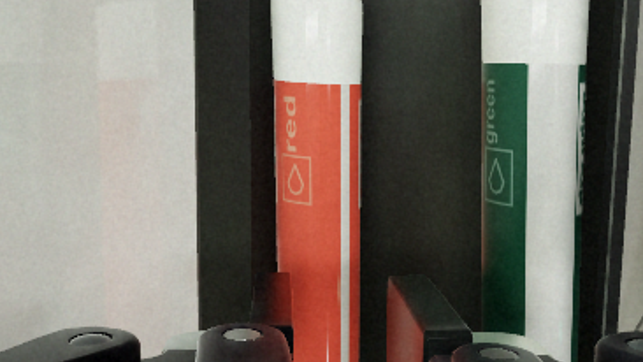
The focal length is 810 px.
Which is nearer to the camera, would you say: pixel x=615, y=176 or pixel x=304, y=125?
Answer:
pixel x=615, y=176
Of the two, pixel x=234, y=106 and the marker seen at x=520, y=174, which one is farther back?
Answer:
pixel x=234, y=106
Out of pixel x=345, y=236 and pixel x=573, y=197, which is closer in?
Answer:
pixel x=573, y=197
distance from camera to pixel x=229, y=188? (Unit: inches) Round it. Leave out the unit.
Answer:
6
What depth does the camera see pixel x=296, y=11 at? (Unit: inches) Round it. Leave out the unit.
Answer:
6
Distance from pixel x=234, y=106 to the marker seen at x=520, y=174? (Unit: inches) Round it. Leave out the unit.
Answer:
2
